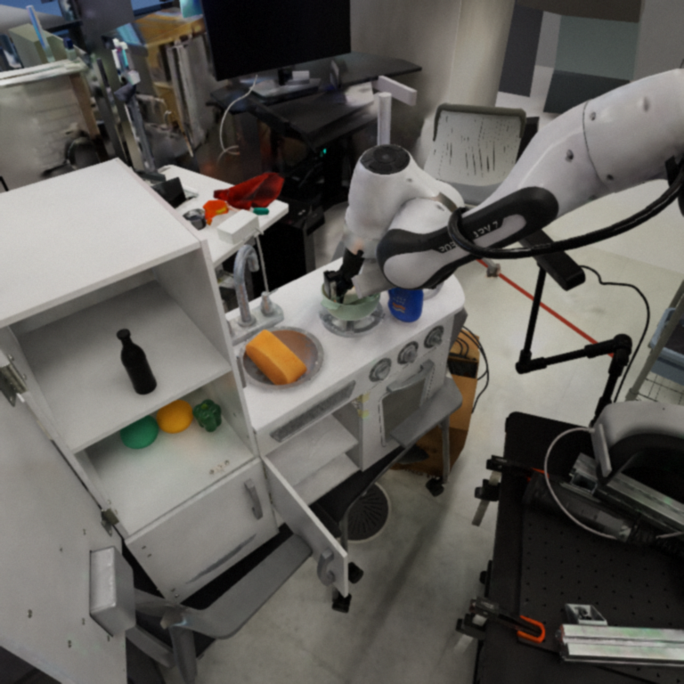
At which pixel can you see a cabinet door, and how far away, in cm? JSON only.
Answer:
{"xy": [322, 547], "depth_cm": 89.9}

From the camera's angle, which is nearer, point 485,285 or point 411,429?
point 411,429

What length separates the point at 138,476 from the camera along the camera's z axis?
0.924m

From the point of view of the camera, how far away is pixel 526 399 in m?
2.060

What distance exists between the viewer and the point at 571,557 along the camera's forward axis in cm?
83.8

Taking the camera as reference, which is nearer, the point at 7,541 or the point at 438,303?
the point at 7,541

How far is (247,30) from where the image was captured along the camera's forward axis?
2297 millimetres

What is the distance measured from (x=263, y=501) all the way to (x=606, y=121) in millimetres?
855

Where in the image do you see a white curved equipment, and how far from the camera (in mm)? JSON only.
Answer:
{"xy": [617, 428], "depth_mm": 866}

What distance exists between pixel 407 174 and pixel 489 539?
1310mm

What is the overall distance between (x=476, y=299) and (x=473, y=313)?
0.364 feet

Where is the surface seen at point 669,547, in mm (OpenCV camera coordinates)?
(507, 318, 805)

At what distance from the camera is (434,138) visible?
85.22 inches

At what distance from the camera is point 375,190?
0.744 metres

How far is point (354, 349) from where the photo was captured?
39.95 inches

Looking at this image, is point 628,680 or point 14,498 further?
point 628,680

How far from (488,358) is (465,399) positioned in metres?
0.685

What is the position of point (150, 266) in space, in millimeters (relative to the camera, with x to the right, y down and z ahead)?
(-221, -87, 599)

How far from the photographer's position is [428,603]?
1.508 meters
